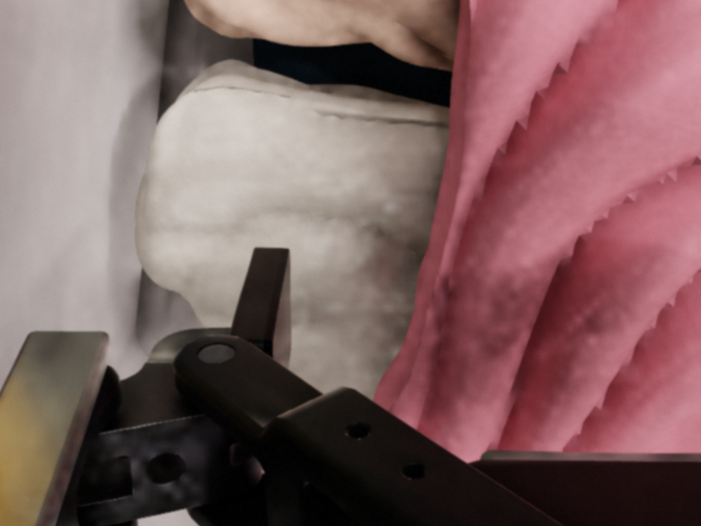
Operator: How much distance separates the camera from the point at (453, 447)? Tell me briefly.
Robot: Roughly 215 mm from the viewpoint.
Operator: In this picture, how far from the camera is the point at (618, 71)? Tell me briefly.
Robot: About 160 mm.
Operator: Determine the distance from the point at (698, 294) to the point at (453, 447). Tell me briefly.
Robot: Roughly 72 mm.
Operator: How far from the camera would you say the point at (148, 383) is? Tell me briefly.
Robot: Depth: 117 mm.
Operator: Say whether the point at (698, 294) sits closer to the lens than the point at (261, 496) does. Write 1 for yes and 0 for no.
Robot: 0
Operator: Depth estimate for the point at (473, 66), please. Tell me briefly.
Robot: About 168 mm.
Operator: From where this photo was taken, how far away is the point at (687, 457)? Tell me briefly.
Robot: That's 100 mm.
